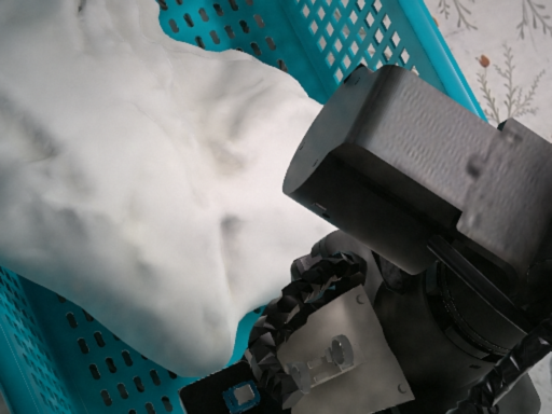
Operator: What distance separates the surface at 36,83 from the camera? (in mm) Reply in plain English.
Robot: About 982 mm.
Operator: what depth is the surface at 124,260 at
(in mm) Reply in plain English.
Robot: It's 959 mm away.
Operator: So how far away from us is the surface at 387,32 in this picture? (in mm) Reply in plain English.
Robot: Close to 1023 mm.
Operator: Check the photo: how much farther is the surface at 63,46 than the surface at 291,304? (in mm) Reply in plain English.
Robot: The surface at 63,46 is farther by 235 mm.
Operator: How far is it from the surface at 493,74 over to the surface at 445,17? (in mm) Reply in plain English.
Robot: Straight line: 43 mm.
Operator: How far away does the surface at 445,17 sit from the point where this was shot? (in mm) Reply in plain English.
Robot: 1127 mm or so.
Operator: How far away does the surface at 493,74 sit from the point where this was shot? (in mm) Reply in plain English.
Robot: That's 1114 mm.
Operator: Not the pixel distance, the real one: how far is the surface at 36,83 from the surface at 291,304? (in mm) Reply in plain English.
Robot: roughly 255 mm
